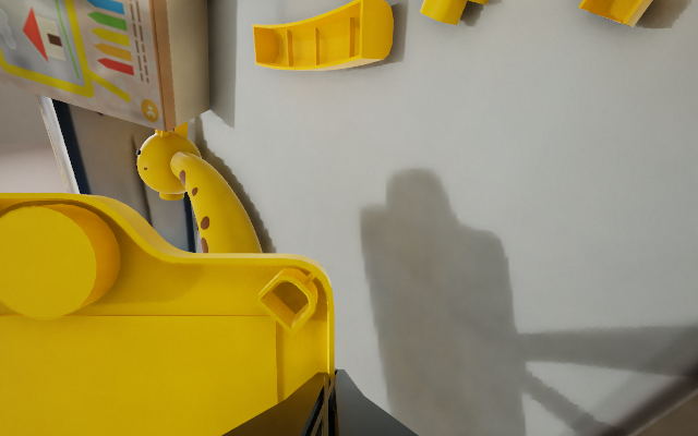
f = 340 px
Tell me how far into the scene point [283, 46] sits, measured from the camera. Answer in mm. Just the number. 191
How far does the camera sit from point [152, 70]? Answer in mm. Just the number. 230
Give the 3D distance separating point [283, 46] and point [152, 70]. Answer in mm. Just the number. 104
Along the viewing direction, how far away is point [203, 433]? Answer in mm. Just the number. 116
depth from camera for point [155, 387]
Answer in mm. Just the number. 114
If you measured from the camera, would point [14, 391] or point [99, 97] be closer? point [14, 391]
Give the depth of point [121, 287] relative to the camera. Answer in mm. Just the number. 111
